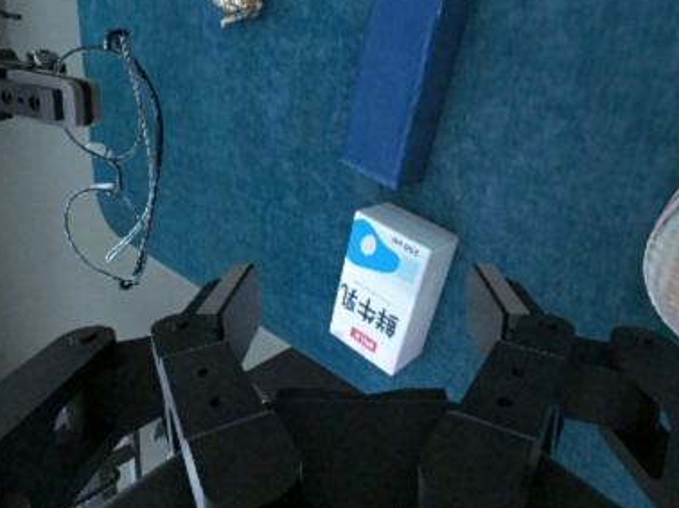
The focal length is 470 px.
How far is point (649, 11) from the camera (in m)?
0.24
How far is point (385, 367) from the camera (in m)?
0.34
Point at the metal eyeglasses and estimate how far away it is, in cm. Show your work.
Position in the image: (112, 121)
Endpoints: (103, 46), (123, 290)
Span in the image = sqrt((123 - 103)**2 + (290 - 46)**2) = 245 px
True span ~ 12.6 cm
Distance from the camera = focal length * true span / span in the image = 470 * 12.6 / 245 = 24.2 cm
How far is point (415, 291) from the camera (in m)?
0.31
